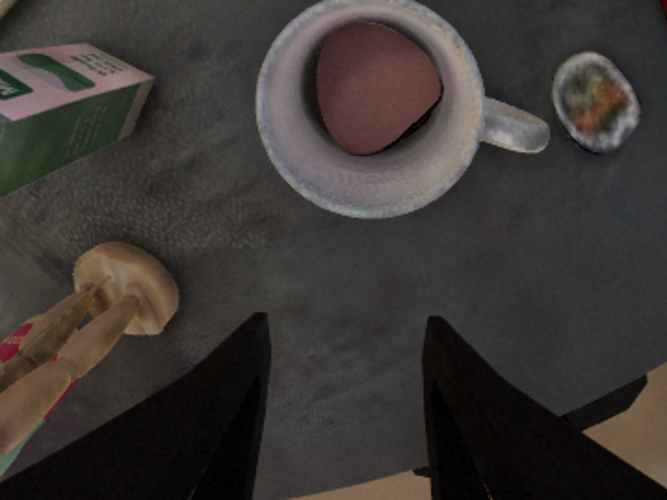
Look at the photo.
Q1. What's the as-the-crow-flies distance from the small oval disc located at (610, 105) to the green drink carton located at (65, 106)?
A: 114 mm
B: 176 mm
C: 270 mm
A1. C

Q2. I want to know how far the green drink carton located at (65, 106) is from the camera.
A: 100 mm
B: 39 mm
C: 63 mm
D: 161 mm
A2. D

Q3. Estimate the camera's range to the small oval disc located at (610, 105).
A: 147 mm
B: 64 mm
C: 97 mm
D: 222 mm
A3. D

Q4. Is it more than 300 mm from the camera to the white patterned mug located at (461, 132)?
A: No
B: Yes
A4. A

Q5. Where along the depth axis is the spot at pixel (223, 489), counting from the camera?
A: 47 mm
B: 87 mm
A5. B

Q6. Measure how far the white patterned mug located at (461, 132) and the spot at pixel (223, 489) are from each other.
A: 78 mm
B: 138 mm
A6. B

Q7. How far does the spot at pixel (604, 322) lie from the point of view of this shot?
A: 280 mm
B: 156 mm
A7. A

Q8. Estimate the true distance between the spot at pixel (366, 311) and the spot at pixel (301, 489).
A: 195 mm
B: 116 mm
A8. A

